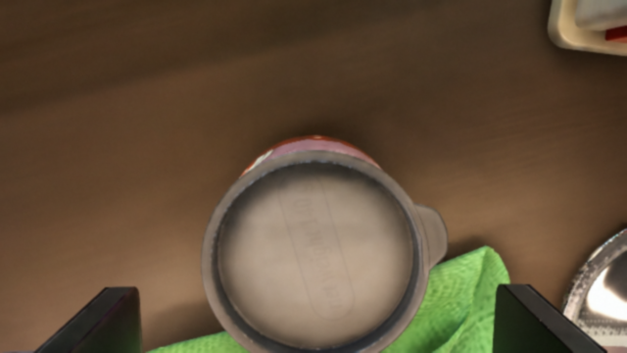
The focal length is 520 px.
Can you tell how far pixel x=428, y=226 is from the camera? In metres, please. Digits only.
0.145
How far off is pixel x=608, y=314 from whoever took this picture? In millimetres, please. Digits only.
206
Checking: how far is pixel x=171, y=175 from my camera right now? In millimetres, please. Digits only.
198
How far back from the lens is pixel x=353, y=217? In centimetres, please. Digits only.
15.2
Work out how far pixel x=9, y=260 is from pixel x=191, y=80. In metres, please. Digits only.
0.101
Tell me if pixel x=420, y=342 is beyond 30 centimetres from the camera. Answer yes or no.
No.
